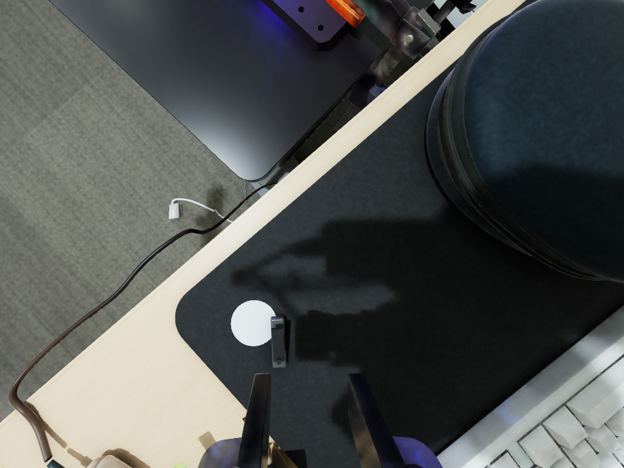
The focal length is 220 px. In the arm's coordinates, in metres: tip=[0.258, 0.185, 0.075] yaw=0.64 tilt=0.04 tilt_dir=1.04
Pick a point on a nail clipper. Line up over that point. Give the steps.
Nail clipper: at (281, 344)
Where the gripper would land: (296, 309)
Gap right in the picture ≈ -0.014 m
Gap up in the picture ≈ -0.020 m
Picture right, in the arm's axes = (cos(yaw), sin(yaw)) = (cos(0.64), sin(0.64)) = (0.802, 0.597)
Picture up, in the arm's axes = (-sin(yaw), cos(yaw)) = (-0.597, 0.802)
Move = gap right × picture right + gap up × picture up = -0.014 × (0.802, 0.597) + (-0.020) × (-0.597, 0.802) = (0.001, -0.024) m
Goal = tip + move = (0.258, 0.185) + (0.001, -0.024) = (0.259, 0.161) m
Length of the move = √(0.001² + (-0.024)²) = 0.024 m
Lined up already (within 0.02 m)? 0.024 ≥ 0.02, so no
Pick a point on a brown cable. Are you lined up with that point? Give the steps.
Brown cable: at (33, 420)
Where the gripper would land: (296, 309)
Gap right in the picture ≈ -0.212 m
Gap up in the picture ≈ -0.084 m
Picture right, in the arm's axes = (cos(yaw), sin(yaw)) = (cos(0.64), sin(0.64)) = (0.802, 0.597)
Picture up, in the arm's axes = (-sin(yaw), cos(yaw)) = (-0.597, 0.802)
Move = gap right × picture right + gap up × picture up = -0.212 × (0.802, 0.597) + (-0.084) × (-0.597, 0.802) = (-0.120, -0.194) m
Goal = tip + move = (0.258, 0.185) + (-0.120, -0.194) = (0.138, -0.009) m
Length of the move = √((-0.120)² + (-0.194)²) = 0.228 m
Lined up (within 0.02 m)? 0.228 ≥ 0.02, so no
